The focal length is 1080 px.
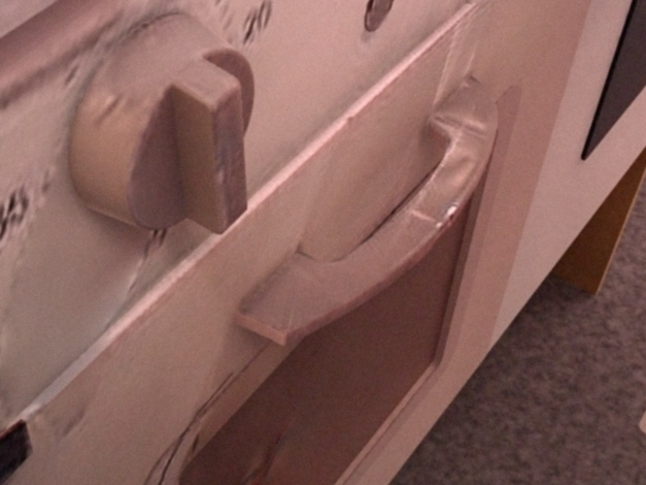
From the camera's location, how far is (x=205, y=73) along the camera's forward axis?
191 millimetres

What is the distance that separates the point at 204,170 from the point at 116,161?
18 millimetres

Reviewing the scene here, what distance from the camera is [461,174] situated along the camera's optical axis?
331 millimetres

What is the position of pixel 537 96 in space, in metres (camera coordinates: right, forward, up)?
(0.088, 0.448, 0.060)

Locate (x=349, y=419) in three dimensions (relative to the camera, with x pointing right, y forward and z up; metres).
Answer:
(0.011, 0.453, -0.074)

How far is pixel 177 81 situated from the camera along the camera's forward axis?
0.190m

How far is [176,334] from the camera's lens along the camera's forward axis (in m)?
0.265

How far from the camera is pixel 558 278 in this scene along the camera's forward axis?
3.156ft

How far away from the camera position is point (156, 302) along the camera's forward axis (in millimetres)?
248

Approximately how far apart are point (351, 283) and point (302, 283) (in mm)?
14

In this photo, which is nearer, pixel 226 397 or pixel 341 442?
pixel 226 397

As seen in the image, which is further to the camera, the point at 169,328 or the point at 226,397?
the point at 226,397

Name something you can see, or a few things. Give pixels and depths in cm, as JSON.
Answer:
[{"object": "oven knob", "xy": [134, 168], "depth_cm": 19.3}]

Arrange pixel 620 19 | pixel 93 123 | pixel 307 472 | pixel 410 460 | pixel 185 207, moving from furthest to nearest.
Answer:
1. pixel 410 460
2. pixel 620 19
3. pixel 307 472
4. pixel 185 207
5. pixel 93 123

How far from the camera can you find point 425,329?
48.9 centimetres

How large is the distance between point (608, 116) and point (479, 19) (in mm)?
279

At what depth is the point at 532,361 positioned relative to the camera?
899 mm

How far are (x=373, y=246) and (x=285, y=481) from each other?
144 millimetres
